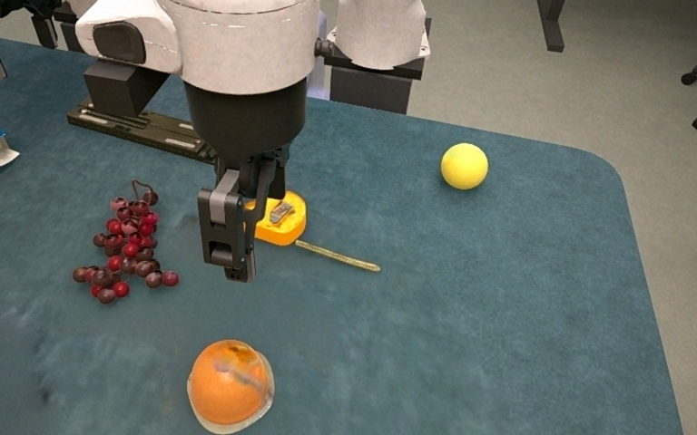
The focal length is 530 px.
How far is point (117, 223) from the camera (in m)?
0.587
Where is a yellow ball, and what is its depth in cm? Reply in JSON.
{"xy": [467, 163], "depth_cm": 66.8}
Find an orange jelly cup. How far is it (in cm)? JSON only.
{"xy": [220, 382], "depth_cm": 44.4}
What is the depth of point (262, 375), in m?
0.473
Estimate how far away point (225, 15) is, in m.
0.252
